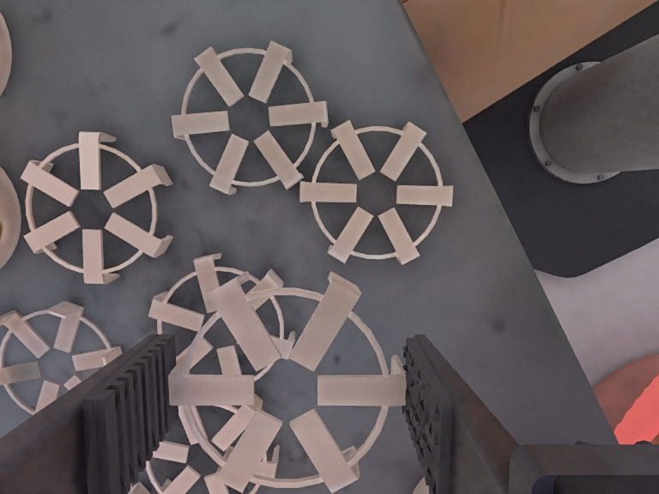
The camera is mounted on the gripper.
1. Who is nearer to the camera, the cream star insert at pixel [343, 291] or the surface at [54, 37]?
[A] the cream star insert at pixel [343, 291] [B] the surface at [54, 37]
[A]
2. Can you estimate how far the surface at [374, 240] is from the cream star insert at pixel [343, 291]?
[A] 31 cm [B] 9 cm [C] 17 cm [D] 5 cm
[B]
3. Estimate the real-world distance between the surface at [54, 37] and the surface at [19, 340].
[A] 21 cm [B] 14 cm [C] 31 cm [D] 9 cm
[B]
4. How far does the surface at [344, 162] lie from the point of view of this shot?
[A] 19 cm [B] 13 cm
[A]
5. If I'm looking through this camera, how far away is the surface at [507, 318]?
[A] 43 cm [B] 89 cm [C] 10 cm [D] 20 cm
[D]
